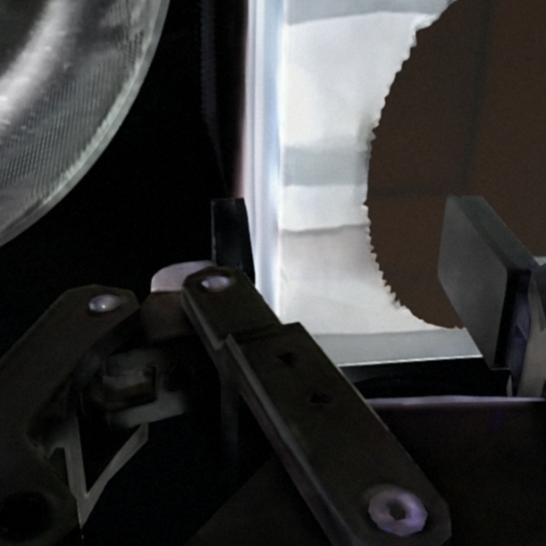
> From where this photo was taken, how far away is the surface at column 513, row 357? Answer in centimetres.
Roughly 14.0 centimetres.
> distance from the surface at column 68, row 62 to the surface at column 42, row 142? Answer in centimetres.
Looks like 3.2 centimetres.
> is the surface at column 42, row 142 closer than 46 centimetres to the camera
yep
